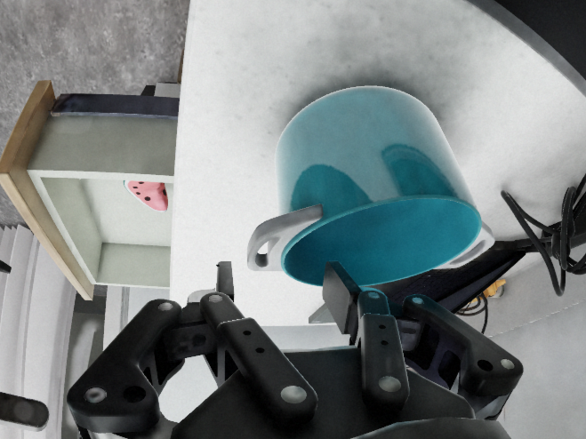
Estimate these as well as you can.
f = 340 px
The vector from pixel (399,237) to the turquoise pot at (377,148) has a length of 11 centimetres.
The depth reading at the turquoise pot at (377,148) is 14 centimetres.
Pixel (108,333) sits 64 centimetres from the camera.
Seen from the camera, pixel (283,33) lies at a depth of 14 centimetres.
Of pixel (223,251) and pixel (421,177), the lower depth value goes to pixel (421,177).
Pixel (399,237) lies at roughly 23 centimetres from the camera.
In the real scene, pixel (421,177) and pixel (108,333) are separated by 74 centimetres, point to point.
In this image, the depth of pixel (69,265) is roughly 45 centimetres.
